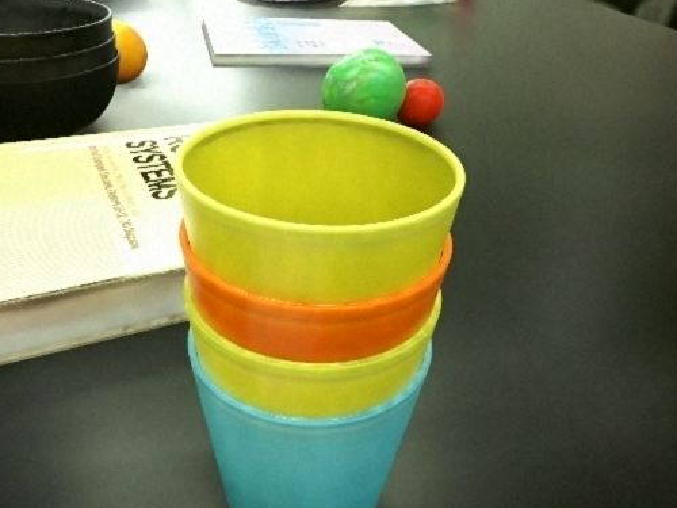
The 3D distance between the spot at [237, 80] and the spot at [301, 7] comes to 45.0 centimetres.
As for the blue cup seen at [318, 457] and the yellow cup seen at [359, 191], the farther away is the yellow cup.
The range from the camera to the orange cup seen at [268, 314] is 14.9 centimetres.
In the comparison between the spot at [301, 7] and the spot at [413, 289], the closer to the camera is the spot at [413, 289].
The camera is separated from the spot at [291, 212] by 21.3 centimetres.
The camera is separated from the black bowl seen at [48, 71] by 45.4 centimetres.
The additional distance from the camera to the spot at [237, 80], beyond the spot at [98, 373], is 40.5 centimetres.
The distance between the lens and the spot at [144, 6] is 100.6 centimetres.
